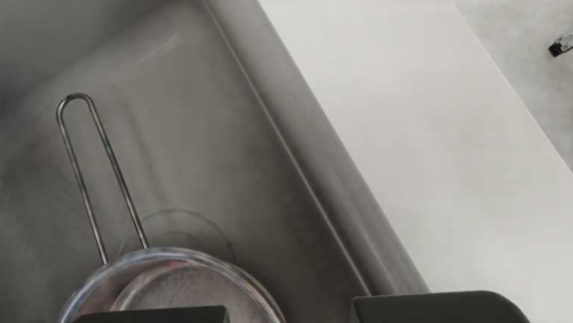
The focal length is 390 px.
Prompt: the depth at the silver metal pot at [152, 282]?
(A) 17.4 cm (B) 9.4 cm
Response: (A)

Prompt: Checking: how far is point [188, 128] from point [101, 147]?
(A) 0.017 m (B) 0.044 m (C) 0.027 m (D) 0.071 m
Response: (B)

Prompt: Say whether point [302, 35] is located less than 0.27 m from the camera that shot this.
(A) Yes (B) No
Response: (A)

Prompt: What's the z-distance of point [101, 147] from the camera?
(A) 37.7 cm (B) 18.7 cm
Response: (B)

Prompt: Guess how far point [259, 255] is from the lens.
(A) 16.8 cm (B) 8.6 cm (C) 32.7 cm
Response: (A)

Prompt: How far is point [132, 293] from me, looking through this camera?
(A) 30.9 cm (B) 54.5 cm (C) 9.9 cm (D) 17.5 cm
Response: (D)

